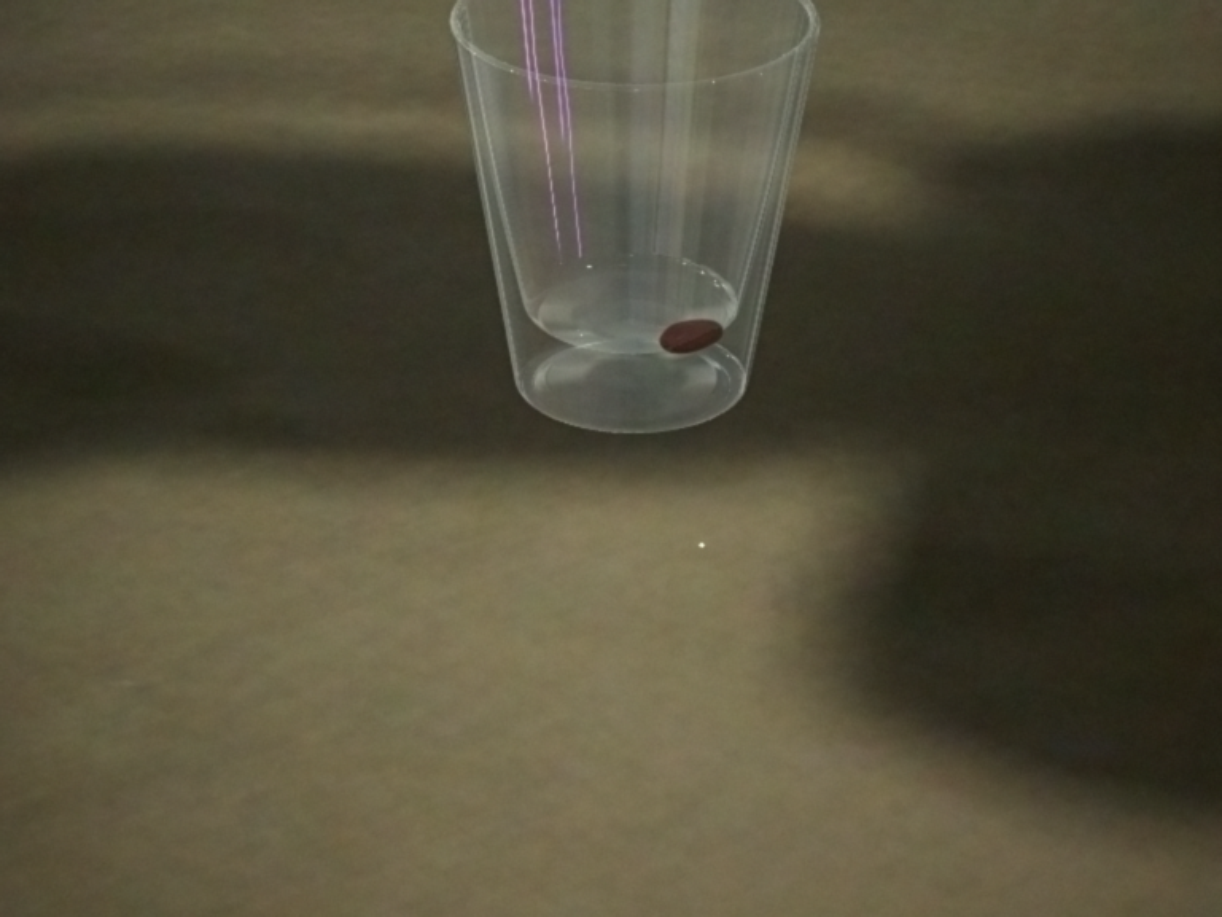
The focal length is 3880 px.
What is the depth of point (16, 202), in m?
0.914
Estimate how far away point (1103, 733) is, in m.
0.707
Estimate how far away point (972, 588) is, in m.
0.754
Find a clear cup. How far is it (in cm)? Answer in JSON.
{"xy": [637, 336], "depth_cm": 79.3}
